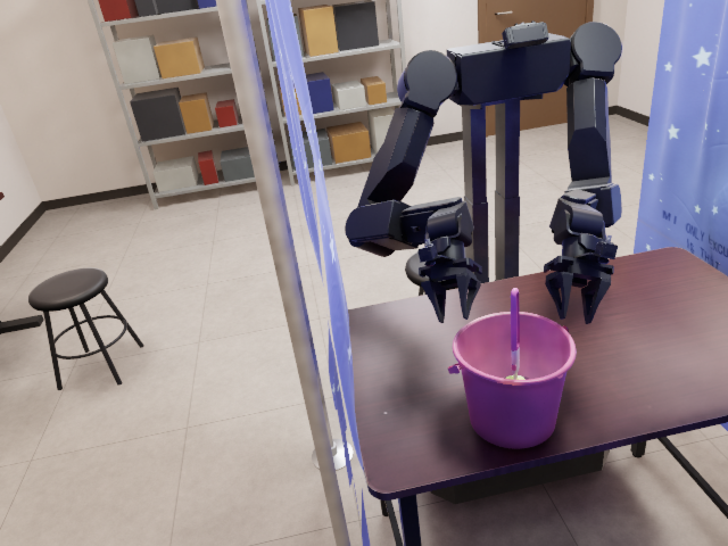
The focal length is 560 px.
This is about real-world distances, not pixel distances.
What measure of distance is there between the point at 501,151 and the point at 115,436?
182.9 centimetres

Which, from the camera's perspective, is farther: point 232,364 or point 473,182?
point 232,364

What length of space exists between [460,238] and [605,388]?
433 mm

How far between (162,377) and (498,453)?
1938 millimetres

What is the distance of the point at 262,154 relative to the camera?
59.1cm

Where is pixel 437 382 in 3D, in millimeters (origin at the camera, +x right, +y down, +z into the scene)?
(156, 233, 1200)

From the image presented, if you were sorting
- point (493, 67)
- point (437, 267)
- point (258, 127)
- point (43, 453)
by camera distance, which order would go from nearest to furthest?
point (258, 127)
point (437, 267)
point (493, 67)
point (43, 453)

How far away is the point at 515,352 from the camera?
38.21 inches

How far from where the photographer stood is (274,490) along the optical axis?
1927 mm

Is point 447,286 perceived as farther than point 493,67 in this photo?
No

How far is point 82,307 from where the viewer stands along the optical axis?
2.41 meters

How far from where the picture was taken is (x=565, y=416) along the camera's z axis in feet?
3.52

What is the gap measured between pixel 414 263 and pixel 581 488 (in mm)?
988

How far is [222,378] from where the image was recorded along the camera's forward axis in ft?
8.21

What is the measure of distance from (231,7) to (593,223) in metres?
0.73

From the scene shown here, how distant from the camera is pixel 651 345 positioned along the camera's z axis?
1.23 m

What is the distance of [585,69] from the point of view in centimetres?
129.0

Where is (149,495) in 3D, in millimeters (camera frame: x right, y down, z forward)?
(-749, 777, 1974)

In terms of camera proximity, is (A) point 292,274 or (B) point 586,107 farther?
(B) point 586,107

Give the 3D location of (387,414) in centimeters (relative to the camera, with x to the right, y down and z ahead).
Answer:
(4.7, 28.4, 113.4)

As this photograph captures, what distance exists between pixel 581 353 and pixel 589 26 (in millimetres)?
750

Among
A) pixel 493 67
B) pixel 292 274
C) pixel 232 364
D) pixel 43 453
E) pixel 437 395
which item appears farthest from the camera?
pixel 232 364

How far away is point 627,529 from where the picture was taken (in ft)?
5.42
